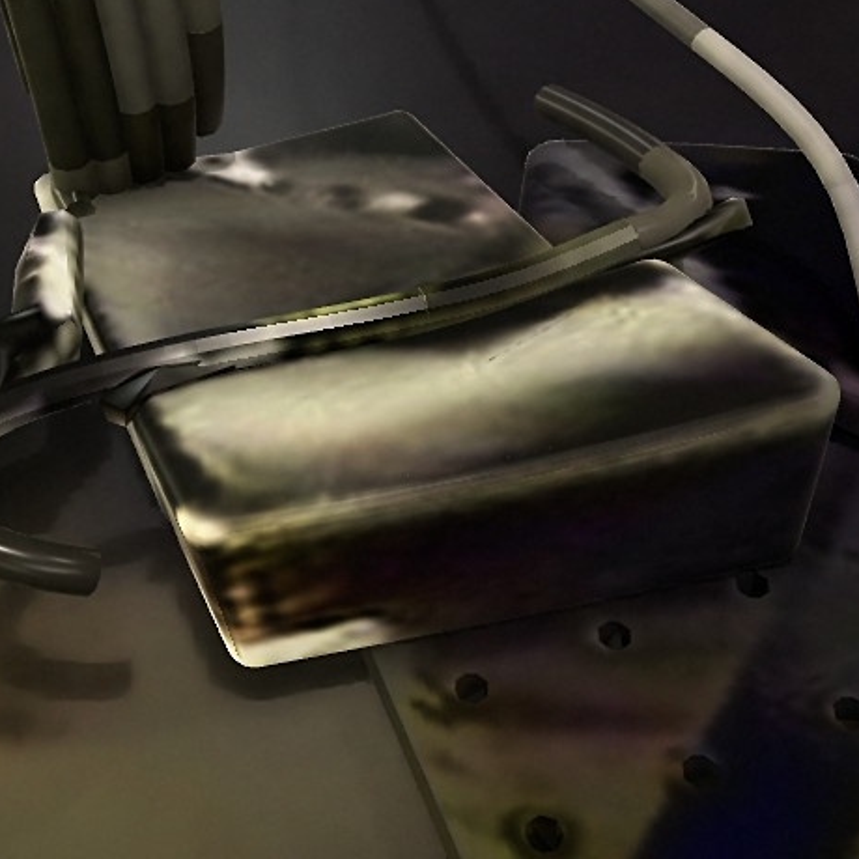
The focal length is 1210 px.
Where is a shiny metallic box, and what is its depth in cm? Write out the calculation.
Location: (546, 495)
Edge pixels: (185, 553), (834, 377)
Size in pixels = √((834 − 185)² + (553 − 377)²) = 672 px
Physical size ≈ 9.7 cm
Distance = focal length × physical size / size in pixels = 1210 × 9.7 / 672 = 17.5 cm
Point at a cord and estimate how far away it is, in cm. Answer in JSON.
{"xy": [682, 193], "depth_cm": 21.5}
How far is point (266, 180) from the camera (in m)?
0.273
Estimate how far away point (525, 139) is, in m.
0.338
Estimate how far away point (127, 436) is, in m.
0.269
